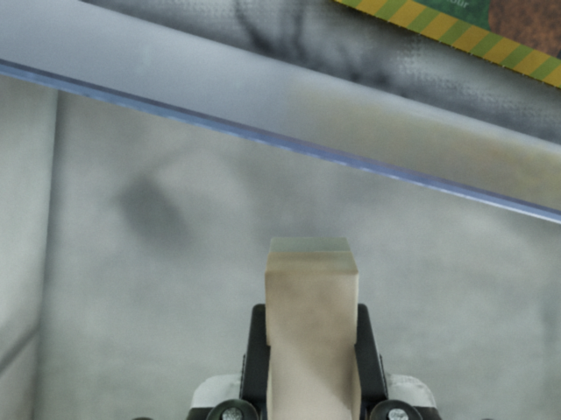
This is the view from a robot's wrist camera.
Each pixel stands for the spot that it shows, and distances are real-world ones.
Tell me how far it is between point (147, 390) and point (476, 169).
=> About 213 millimeters
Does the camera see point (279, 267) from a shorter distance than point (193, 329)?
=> Yes
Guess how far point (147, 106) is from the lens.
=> About 55 millimeters
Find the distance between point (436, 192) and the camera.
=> About 180 millimeters
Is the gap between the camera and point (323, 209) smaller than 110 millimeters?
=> No
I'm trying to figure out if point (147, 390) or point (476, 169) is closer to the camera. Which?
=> Point (476, 169)
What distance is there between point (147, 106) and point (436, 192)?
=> About 149 millimeters
